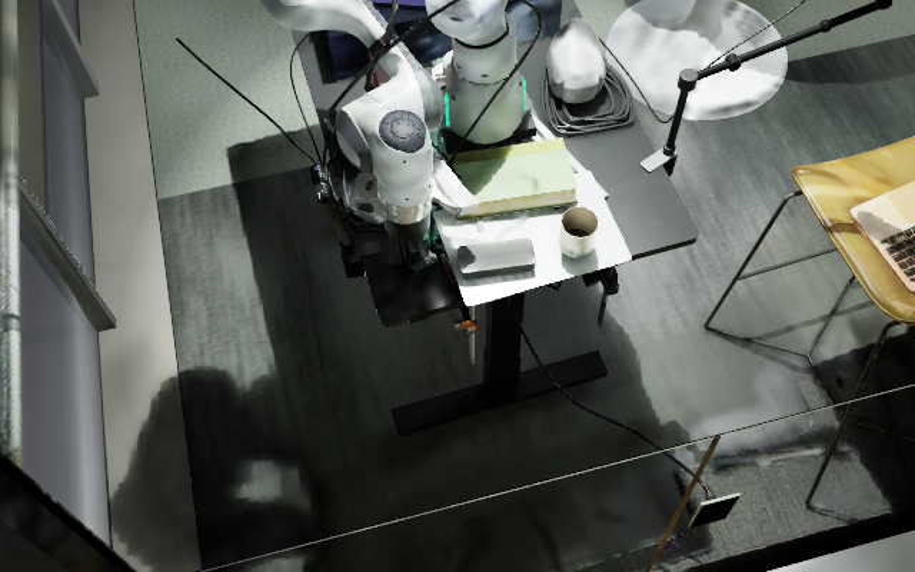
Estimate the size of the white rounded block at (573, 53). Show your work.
True size ≈ 16.1 cm
Endpoints: (569, 20), (581, 102)
Size in pixels = √((581 - 569)² + (102 - 20)²) = 83 px
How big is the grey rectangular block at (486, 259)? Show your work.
True size ≈ 12.9 cm
Endpoints: (459, 263), (534, 253)
Size in pixels = √((534 - 459)² + (263 - 253)²) = 76 px
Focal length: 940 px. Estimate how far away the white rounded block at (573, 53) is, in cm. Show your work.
Depth = focal length · true size / size in pixels = 940 · 16.1 / 83 = 182.3 cm
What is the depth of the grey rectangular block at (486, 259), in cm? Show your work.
Depth = focal length · true size / size in pixels = 940 · 12.9 / 76 = 159.6 cm
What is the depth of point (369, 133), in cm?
139.3
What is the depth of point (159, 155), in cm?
305.5
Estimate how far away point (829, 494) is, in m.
2.394
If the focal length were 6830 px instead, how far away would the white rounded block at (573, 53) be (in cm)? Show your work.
Depth = focal length · true size / size in pixels = 6830 · 16.1 / 83 = 1324.9 cm
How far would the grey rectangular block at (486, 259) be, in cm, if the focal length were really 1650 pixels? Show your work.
Depth = focal length · true size / size in pixels = 1650 · 12.9 / 76 = 280.1 cm
